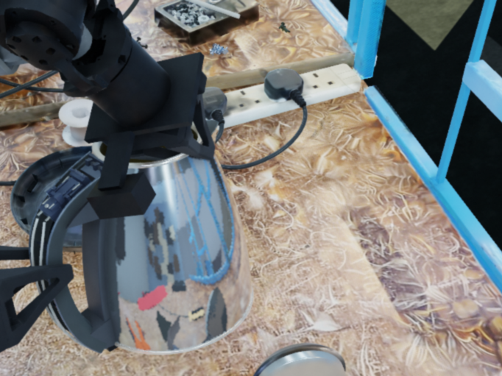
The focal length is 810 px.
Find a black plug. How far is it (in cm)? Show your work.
Position in the image: (288, 90)
Edge pixels: (264, 81), (303, 89)
Span in the image = sqrt((303 - 264)^2 + (89 - 81)^2) = 40 px
True span: about 5.3 cm
Distance = focal length * true span / span in the image = 810 * 5.3 / 40 = 107.3 cm
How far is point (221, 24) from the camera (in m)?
1.215
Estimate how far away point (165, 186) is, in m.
0.695
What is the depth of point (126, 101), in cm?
61.6
